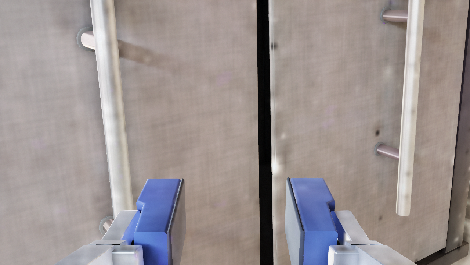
fingertips to the point at x=408, y=28: right 11.3 centimeters, then up 3.7 centimeters, then forward 18.1 centimeters
the point at x=10, y=210 separation from fingertips: 12.7 centimeters
the point at x=393, y=88 lateral displacement from the gripper axis: right 11.7 centimeters
lens-to-point at x=393, y=88 distance: 36.0 centimeters
